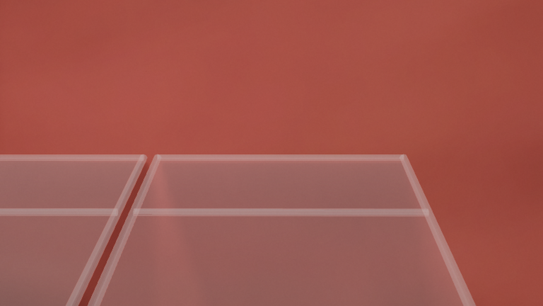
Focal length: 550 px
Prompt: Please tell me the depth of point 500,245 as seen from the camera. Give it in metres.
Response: That's 0.168 metres.

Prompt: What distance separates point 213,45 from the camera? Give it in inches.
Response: Around 7.2 inches.

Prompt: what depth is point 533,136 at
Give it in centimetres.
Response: 17.5 centimetres or so.

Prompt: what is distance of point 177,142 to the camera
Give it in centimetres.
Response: It's 17.6 centimetres away.

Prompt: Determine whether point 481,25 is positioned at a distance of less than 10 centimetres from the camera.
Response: Nope.

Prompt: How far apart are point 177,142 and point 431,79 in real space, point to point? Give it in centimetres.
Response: Somewhere around 8.4 centimetres.

